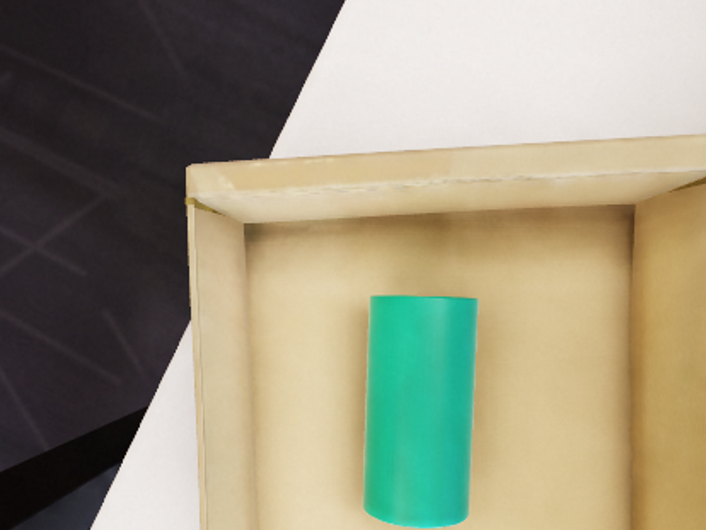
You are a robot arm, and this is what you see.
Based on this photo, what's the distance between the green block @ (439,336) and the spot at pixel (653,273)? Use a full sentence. The green block @ (439,336) and the spot at pixel (653,273) sit about 0.062 metres from each other.
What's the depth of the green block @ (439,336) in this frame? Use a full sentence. The distance between the lens and the green block @ (439,336) is 0.148 metres.
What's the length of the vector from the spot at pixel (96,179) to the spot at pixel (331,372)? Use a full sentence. The straight-line distance between the spot at pixel (96,179) and the spot at pixel (331,372) is 0.900 metres.
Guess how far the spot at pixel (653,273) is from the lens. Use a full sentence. The z-distance from the camera to the spot at pixel (653,273) is 0.163 metres.
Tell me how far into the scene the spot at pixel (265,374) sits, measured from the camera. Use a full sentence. The distance between the lens and the spot at pixel (265,374) is 0.179 metres.
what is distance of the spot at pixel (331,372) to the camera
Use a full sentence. The spot at pixel (331,372) has a depth from the camera of 0.178 metres.
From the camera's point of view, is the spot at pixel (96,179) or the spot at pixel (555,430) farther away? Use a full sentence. Of the spot at pixel (555,430) and the spot at pixel (96,179), the more distant from the viewpoint is the spot at pixel (96,179).
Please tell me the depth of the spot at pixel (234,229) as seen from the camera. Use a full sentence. The spot at pixel (234,229) appears at a camera distance of 0.172 metres.
